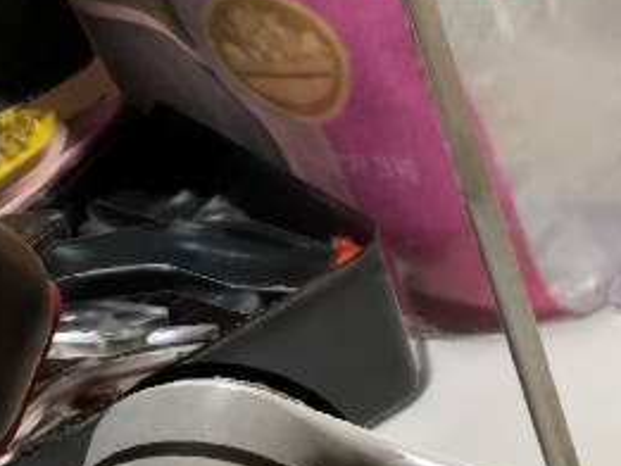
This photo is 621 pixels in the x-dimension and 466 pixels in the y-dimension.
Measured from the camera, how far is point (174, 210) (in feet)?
8.991

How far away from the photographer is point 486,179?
6.878ft

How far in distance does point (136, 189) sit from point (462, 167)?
2.472 feet

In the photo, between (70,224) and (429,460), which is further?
(70,224)

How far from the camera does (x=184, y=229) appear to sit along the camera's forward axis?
2.658 m

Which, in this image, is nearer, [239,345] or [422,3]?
[422,3]

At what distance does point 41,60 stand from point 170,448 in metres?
1.236

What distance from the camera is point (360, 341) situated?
2.641 m

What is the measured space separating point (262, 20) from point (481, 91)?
0.102 meters

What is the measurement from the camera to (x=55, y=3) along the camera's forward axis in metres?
2.828

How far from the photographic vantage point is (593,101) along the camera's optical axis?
2.639 m

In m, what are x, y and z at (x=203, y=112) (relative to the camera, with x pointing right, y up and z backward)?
(-0.050, 0.056, -2.774)

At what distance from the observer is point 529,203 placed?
104.16 inches

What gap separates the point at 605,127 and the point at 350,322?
0.142 m

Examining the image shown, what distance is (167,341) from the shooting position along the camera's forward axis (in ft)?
8.622

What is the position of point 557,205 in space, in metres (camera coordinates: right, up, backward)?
(0.110, 0.012, -2.651)

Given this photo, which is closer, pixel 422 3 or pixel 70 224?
pixel 422 3
